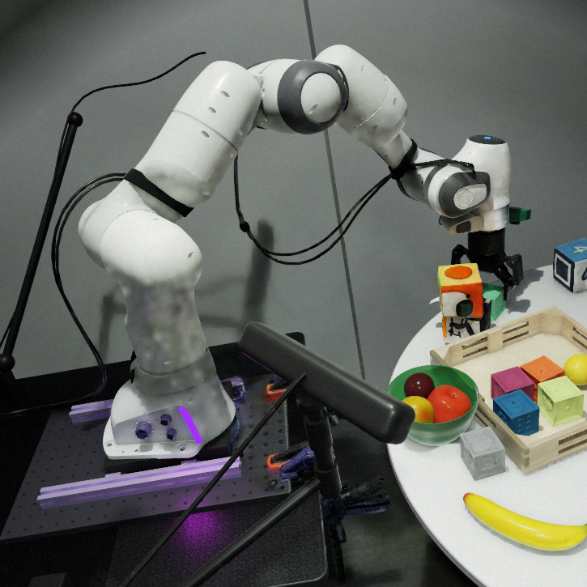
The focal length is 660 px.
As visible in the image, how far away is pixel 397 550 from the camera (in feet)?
5.913

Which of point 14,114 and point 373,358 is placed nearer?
point 14,114

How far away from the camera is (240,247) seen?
202.8 centimetres

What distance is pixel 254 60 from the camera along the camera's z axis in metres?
1.751

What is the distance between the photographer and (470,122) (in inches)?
73.37

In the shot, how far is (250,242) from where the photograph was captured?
6.630 ft

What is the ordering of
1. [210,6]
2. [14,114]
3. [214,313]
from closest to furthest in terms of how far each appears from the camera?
[210,6] < [14,114] < [214,313]

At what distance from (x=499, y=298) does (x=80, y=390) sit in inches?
34.97

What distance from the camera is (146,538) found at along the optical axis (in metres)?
0.995

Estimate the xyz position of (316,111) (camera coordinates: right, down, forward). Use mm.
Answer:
(33, -259, 942)

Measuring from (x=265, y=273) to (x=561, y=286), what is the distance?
3.036ft

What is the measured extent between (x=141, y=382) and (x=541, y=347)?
761mm

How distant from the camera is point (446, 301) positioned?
1256 millimetres

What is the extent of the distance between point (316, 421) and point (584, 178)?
5.703 feet

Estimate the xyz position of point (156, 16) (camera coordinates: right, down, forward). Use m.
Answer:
(-0.345, -0.700, 1.687)

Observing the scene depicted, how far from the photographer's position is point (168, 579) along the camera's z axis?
925mm
